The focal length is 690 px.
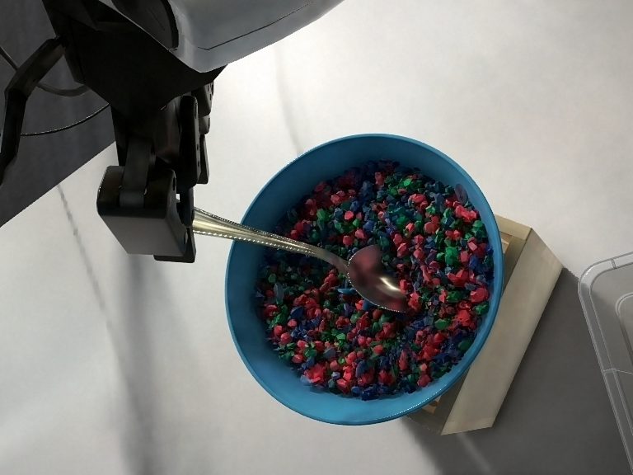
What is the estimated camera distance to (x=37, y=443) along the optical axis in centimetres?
76.3

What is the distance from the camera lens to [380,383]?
1.343 feet

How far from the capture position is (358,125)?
0.660 meters

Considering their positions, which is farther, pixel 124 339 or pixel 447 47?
pixel 124 339

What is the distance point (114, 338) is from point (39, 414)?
129 mm

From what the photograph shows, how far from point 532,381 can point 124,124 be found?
39.7cm

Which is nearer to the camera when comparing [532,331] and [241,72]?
[532,331]

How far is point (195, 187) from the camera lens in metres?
0.735

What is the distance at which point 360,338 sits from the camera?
430mm

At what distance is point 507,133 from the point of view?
0.593 m

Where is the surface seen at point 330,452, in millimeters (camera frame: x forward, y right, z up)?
(607, 12, -188)

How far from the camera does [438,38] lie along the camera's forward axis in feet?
2.103

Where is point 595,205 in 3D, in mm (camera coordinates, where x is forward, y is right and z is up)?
(548, 220, 25)

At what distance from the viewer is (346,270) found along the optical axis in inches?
16.74

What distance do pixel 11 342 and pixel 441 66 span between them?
57.6 cm

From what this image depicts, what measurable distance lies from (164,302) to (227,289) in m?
0.301
